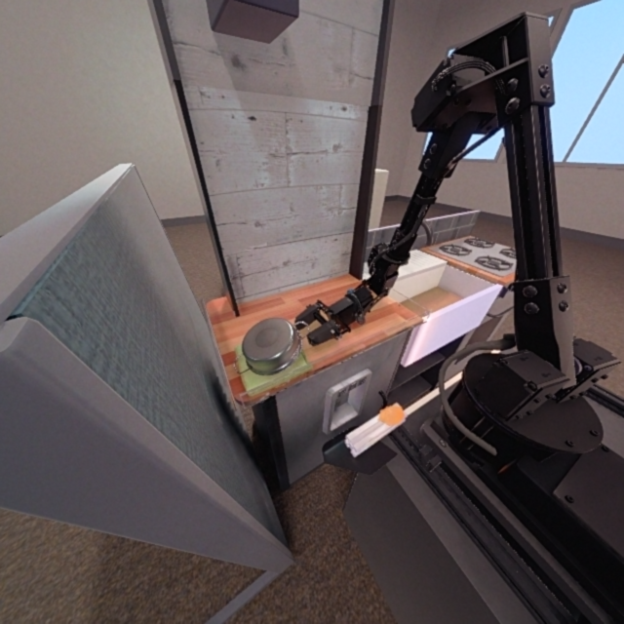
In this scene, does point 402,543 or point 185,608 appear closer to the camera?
point 402,543

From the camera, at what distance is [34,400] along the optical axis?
0.06 meters

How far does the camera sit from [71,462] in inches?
3.13

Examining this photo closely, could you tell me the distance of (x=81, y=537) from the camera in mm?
565

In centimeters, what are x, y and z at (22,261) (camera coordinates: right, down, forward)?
(-11.6, -2.0, 8.8)

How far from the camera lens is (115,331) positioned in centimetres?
12.0

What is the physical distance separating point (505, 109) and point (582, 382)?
0.747ft

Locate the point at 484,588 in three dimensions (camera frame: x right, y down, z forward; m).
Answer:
(0.161, 0.259, 0.204)

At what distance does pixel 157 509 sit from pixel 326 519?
0.67 m

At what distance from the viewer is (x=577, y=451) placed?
0.16 meters

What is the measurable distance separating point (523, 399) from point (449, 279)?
0.64 m

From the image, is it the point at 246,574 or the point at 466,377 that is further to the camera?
the point at 246,574

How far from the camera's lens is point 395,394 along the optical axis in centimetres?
87.2

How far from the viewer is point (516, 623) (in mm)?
189

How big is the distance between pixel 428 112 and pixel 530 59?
0.217 ft

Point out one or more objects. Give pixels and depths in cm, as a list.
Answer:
- silver metal pot [277,347]: 31.7 cm

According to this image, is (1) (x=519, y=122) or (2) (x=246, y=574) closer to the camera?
(1) (x=519, y=122)

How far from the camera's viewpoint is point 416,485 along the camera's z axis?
26.7 centimetres
